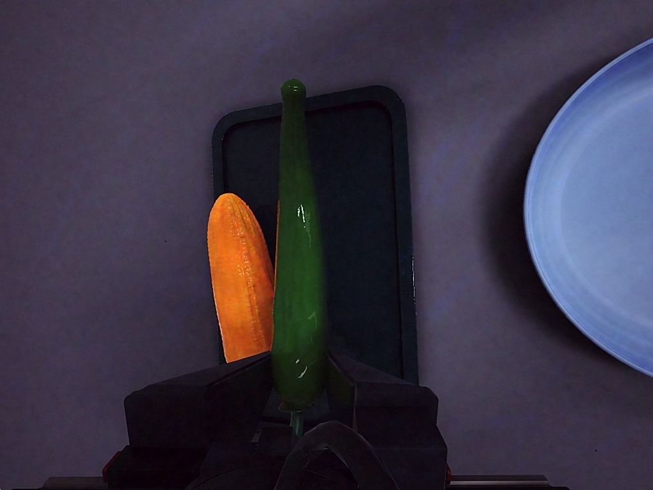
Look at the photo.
### Depth of the green vegetable at (298, 338) from the viewer, in cm?
Maybe 14.5 cm.

### Depth of the spot at pixel (94, 386) from the viewer, in cm?
Maybe 29.3 cm.

### Depth of the spot at pixel (127, 361) from the viewer, in cm?
Maybe 28.2 cm.

### Depth of the spot at pixel (200, 4) from the viewer, in cm?
Maybe 26.3 cm.

### Depth of the spot at pixel (534, 232) from the viewer, in cm?
Maybe 18.2 cm.

### Depth of the spot at pixel (284, 176) from the viewer, in cm?
Maybe 15.3 cm.

### What's the camera depth reading for the spot at pixel (110, 305), in cm?
The camera is 28.8 cm from the spot at pixel (110, 305).

### If I'm looking through this camera, how far away is the spot at pixel (10, 325), in cm?
I'd estimate 32.6 cm.

